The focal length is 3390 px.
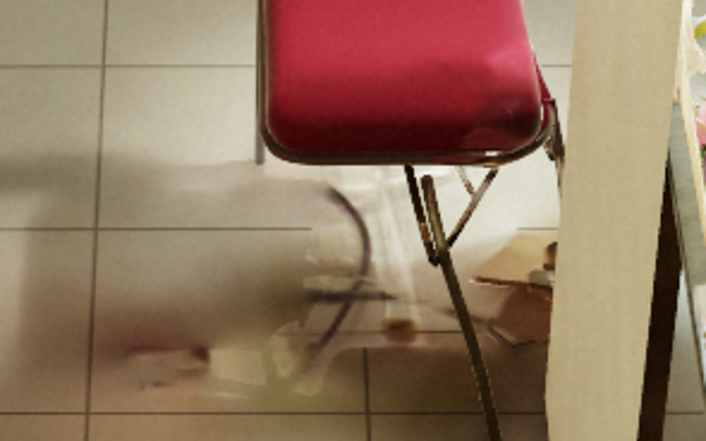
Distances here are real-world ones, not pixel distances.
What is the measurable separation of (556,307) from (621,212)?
79.6cm

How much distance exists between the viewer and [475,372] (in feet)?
15.584

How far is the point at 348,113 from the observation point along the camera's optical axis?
4641 mm

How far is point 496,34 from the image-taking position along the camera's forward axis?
478.2 centimetres

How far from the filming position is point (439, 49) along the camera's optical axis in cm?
474.8

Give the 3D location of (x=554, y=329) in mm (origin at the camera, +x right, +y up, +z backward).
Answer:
(280, -152, -4732)

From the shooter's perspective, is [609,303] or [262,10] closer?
[609,303]

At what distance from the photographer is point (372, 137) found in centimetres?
464.9

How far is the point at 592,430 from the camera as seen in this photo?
4.228m

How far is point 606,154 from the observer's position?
4061 mm

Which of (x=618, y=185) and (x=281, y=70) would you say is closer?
(x=618, y=185)

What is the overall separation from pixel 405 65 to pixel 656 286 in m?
0.481

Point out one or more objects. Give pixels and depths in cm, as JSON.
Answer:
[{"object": "red chair", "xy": [470, 56], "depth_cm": 473.7}]

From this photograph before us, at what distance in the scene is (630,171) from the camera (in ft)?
12.522

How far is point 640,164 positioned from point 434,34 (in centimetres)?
108.6

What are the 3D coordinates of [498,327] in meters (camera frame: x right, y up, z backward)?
(0.213, -0.156, -4.968)

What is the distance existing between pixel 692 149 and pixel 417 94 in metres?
0.610

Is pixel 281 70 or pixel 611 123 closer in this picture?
pixel 611 123
